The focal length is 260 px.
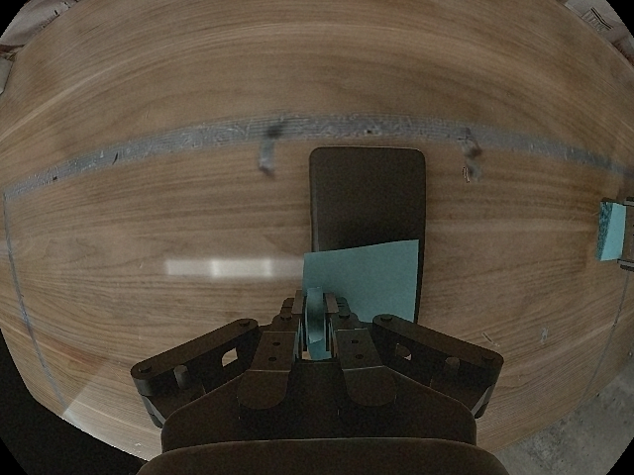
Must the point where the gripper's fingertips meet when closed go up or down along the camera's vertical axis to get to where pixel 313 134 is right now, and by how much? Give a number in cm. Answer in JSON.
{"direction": "up", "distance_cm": 11.8}

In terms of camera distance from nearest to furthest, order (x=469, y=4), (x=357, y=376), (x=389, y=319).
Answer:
(x=357, y=376)
(x=389, y=319)
(x=469, y=4)

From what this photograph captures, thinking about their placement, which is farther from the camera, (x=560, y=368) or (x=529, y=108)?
(x=560, y=368)

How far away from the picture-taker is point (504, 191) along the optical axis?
0.19 metres

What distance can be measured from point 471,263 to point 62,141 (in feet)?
1.44

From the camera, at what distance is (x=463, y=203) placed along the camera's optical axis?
0.618 feet

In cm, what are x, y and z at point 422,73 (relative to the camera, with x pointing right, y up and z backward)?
(8.7, 13.5, -17.0)

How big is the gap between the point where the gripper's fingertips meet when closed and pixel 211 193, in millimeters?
117

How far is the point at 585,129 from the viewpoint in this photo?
0.565ft

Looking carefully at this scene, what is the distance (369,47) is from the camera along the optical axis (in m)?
0.17

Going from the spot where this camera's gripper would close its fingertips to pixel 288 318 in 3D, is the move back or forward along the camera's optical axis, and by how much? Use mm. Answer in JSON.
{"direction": "back", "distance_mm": 41}

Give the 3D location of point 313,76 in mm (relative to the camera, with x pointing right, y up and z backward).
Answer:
(-3, 123, -172)

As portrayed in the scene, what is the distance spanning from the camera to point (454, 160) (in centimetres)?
18.3

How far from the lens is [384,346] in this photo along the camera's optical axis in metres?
0.10

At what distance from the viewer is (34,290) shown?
0.20 meters

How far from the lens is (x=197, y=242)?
0.631 ft

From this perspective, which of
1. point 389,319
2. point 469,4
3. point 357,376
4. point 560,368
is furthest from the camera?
point 560,368

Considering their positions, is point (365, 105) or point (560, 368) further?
point (560, 368)

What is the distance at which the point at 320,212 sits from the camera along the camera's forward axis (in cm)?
17.2

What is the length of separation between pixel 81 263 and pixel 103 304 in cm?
5.1

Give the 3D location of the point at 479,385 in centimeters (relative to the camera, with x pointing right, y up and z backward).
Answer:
(5.3, -4.9, -6.3)

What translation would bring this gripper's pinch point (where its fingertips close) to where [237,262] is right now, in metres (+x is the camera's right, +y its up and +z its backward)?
(-0.061, 0.022, -0.046)

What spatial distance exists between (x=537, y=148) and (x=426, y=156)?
13.5 cm

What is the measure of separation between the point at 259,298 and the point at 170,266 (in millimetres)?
82

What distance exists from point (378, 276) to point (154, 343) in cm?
22.5

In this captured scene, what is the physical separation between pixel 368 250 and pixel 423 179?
0.07 metres
